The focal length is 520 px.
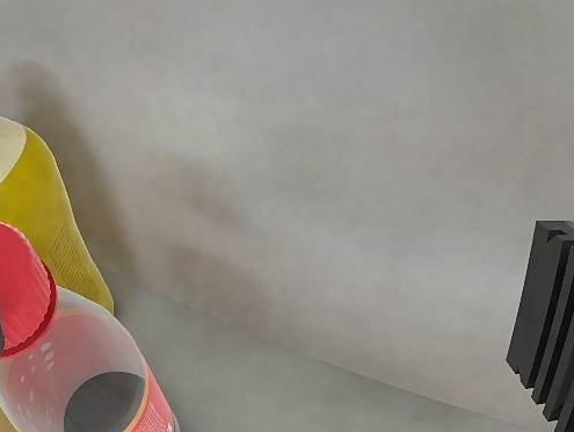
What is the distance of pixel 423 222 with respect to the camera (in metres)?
0.191

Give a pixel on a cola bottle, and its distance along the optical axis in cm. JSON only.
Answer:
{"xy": [118, 411], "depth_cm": 15.9}

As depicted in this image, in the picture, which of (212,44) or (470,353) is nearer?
(212,44)

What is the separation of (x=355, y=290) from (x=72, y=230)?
0.480ft

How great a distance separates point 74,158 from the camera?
0.835ft

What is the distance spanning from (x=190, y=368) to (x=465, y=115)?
251 mm

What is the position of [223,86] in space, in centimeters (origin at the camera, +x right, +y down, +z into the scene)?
(-2.2, -4.5, 17.5)

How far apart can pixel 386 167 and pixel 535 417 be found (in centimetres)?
23.4

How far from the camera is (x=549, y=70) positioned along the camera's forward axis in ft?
0.404

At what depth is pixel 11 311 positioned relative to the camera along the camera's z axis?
10.4cm

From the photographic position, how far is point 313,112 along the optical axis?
169mm

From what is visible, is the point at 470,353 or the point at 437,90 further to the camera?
the point at 470,353

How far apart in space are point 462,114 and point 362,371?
0.735 feet

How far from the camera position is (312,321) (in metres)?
0.294

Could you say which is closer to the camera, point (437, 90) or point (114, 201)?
point (437, 90)

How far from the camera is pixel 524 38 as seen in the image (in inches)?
4.70

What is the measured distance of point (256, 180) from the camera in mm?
210

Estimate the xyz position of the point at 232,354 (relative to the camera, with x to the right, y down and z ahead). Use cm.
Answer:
(-3.6, 9.2, 33.4)
